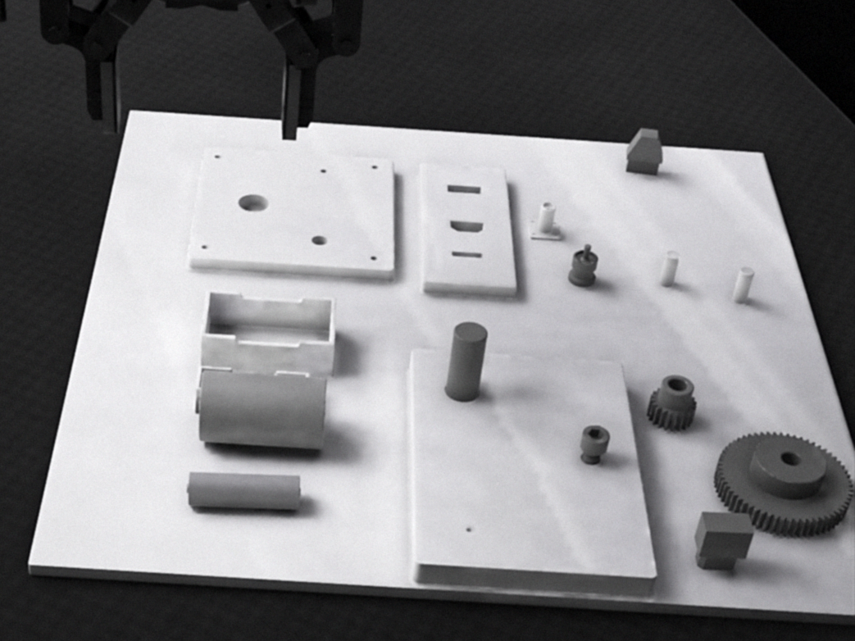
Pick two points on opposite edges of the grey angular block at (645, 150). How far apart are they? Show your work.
True span ≈ 2.7 cm
Opposite edges: (642, 174), (648, 128)
Span in pixels = √((648 - 642)² + (174 - 128)²) = 46 px
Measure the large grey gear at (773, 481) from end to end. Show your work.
True span ≈ 6.2 cm
Opposite edges: (718, 463), (848, 506)
Span in pixels = √((848 - 718)² + (506 - 463)²) = 137 px
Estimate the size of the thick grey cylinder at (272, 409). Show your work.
True span ≈ 6.2 cm
Opposite edges: (195, 405), (325, 413)
Span in pixels = √((325 - 195)² + (413 - 405)²) = 130 px
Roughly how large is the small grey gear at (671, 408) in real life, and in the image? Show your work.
True span ≈ 2.8 cm
Opposite edges: (666, 431), (680, 375)
Span in pixels = √((680 - 666)² + (431 - 375)²) = 58 px
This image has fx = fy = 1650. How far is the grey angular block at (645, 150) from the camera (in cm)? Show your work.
Distance = focal length × true span / span in pixels = 1650 × 2.7 / 46 = 96.8 cm
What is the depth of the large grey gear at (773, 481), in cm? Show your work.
Distance = focal length × true span / span in pixels = 1650 × 6.2 / 137 = 74.7 cm
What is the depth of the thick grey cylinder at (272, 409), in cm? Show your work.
Distance = focal length × true span / span in pixels = 1650 × 6.2 / 130 = 78.7 cm
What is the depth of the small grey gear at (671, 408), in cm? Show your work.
Distance = focal length × true span / span in pixels = 1650 × 2.8 / 58 = 79.7 cm
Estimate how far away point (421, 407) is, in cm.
78.6
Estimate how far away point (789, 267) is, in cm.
91.4
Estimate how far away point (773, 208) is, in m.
0.96
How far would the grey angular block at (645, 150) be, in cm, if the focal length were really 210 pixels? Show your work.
Distance = focal length × true span / span in pixels = 210 × 2.7 / 46 = 12.3 cm
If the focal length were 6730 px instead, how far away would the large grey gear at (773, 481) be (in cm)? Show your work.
Distance = focal length × true span / span in pixels = 6730 × 6.2 / 137 = 304.6 cm
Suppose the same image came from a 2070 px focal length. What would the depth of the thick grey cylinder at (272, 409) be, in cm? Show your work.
Distance = focal length × true span / span in pixels = 2070 × 6.2 / 130 = 98.7 cm
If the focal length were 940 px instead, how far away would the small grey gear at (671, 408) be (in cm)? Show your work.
Distance = focal length × true span / span in pixels = 940 × 2.8 / 58 = 45.4 cm
